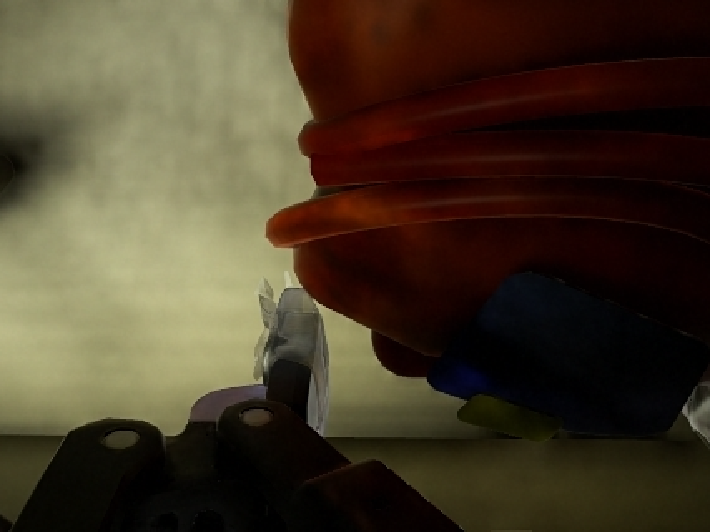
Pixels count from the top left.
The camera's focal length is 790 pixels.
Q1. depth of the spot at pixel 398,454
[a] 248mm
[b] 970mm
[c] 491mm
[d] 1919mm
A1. [a]

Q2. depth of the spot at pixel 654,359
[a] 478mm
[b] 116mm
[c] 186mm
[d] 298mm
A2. [b]

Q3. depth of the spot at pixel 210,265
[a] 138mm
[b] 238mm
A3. [b]

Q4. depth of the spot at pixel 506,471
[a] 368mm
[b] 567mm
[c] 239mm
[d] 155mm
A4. [c]

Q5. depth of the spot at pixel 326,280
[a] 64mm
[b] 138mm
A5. [b]

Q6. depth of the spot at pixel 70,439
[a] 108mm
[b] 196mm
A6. [a]

